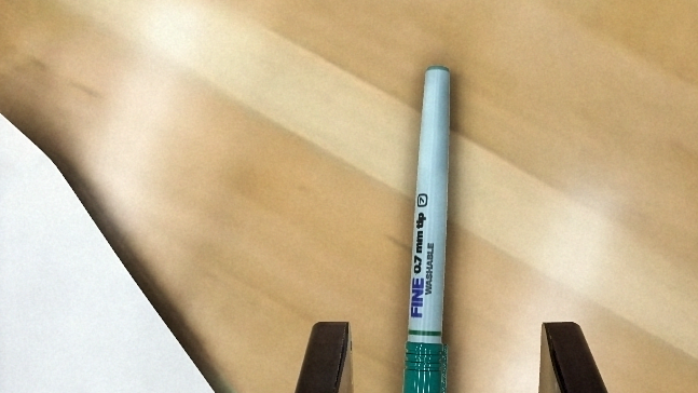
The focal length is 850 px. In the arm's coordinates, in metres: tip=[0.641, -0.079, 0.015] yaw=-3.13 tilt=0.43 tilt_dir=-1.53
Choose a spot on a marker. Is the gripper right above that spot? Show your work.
Marker: pixel (432, 316)
Where the gripper would land: (438, 333)
Error right in the picture ≈ -0.002 m
Error up in the picture ≈ 0.005 m
Picture right, in the arm's axes = (cos(yaw), sin(yaw)) = (cos(-3.13), sin(-3.13)) = (-1.000, -0.012)
Picture up, in the arm's axes = (-sin(yaw), cos(yaw)) = (0.012, -1.000)
Move = error right × picture right + error up × picture up = -0.002 × (-1.000, -0.012) + 0.005 × (0.012, -1.000) = (0.002, -0.005) m
Goal = tip + move = (0.641, -0.079) + (0.002, -0.005) = (0.643, -0.084) m
Distance to move = √(0.002² + (-0.005)²) = 0.005 m
Lined up (within 0.02 m)? 0.005 < 0.02, so yes
